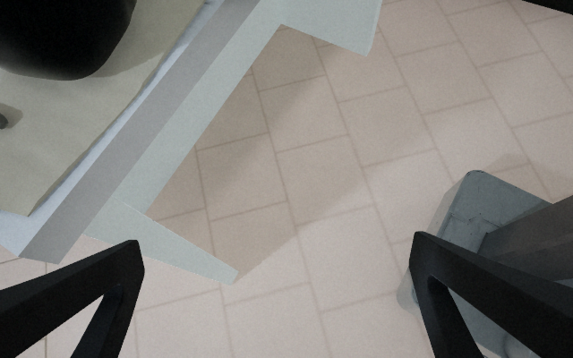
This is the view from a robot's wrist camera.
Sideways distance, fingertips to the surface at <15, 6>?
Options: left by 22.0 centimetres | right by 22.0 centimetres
left by 22.0 centimetres
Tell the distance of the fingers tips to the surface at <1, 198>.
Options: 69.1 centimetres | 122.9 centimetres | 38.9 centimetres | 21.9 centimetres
38.9 centimetres
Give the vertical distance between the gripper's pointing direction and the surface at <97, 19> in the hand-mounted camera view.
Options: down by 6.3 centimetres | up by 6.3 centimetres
up by 6.3 centimetres
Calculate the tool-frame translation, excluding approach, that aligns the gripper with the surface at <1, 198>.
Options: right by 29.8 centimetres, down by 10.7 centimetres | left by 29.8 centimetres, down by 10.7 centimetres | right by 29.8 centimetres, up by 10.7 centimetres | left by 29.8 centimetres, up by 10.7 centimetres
left by 29.8 centimetres, down by 10.7 centimetres
